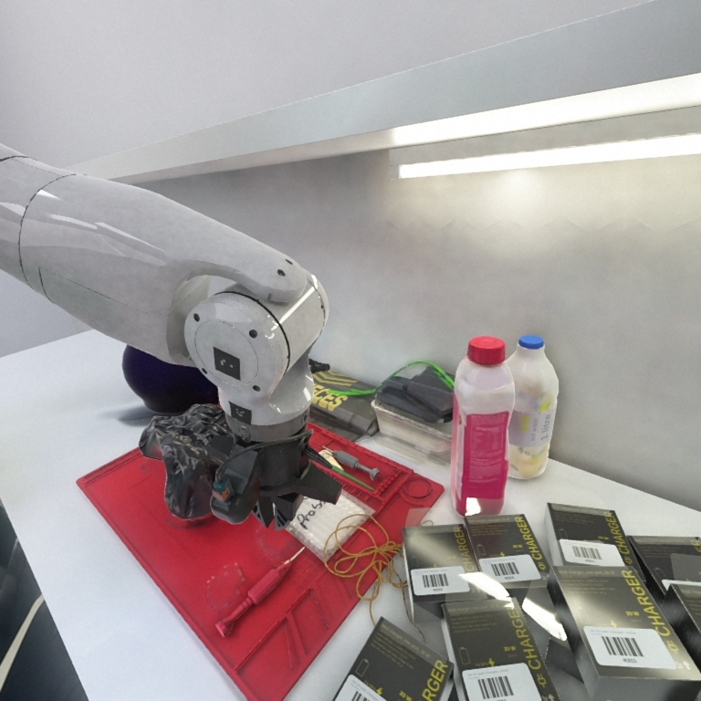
(1) From where this photo was taken, how far away is the black box near (435, 556)?
Solution: 421 mm
(2) How much farther into the scene does the plastic container near (406, 433) lie than the red screwdriver near (223, 625)?
Solution: 241 mm
(3) At what distance from the camera does the point at (245, 369) appear?
Solution: 262 mm
(4) Can you measure the red screwdriver near (223, 625) to the point at (245, 369)?
Solution: 300 mm
(5) For my depth test, please say which of the point at (340, 405) and the point at (667, 375) is the farther object.
Solution: the point at (340, 405)
